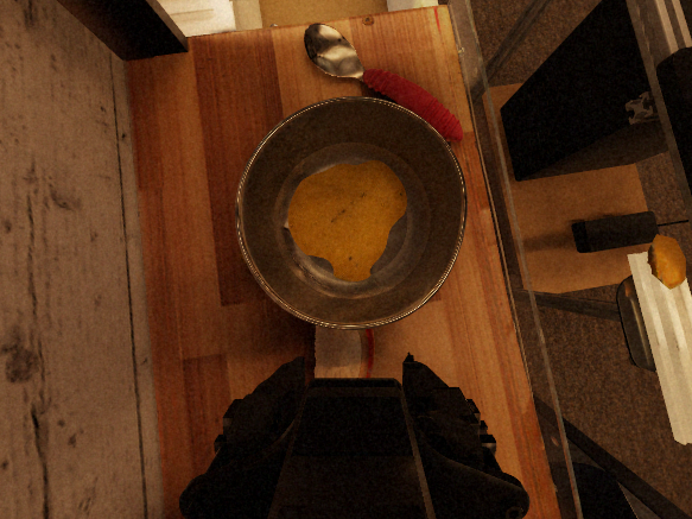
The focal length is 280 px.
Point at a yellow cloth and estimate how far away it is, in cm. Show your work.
Pixel: (357, 233)
Opposite edges: (319, 257), (372, 160)
Apparent span = sqrt((372 - 319)^2 + (257 - 160)^2) = 111 px
Physical span: about 7.4 cm
Depth = focal length * physical span / apparent span = 280 * 7.4 / 111 = 18.7 cm
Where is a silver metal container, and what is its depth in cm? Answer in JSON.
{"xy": [443, 215], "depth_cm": 16.2}
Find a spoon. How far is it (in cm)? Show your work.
Pixel: (344, 62)
Opposite edges: (304, 33), (462, 140)
Apparent span = sqrt((462 - 304)^2 + (140 - 33)^2) = 191 px
Physical span: about 13.6 cm
Depth = focal length * physical span / apparent span = 280 * 13.6 / 191 = 19.9 cm
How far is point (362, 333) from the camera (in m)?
0.164
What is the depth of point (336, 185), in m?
0.189
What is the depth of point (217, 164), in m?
0.202
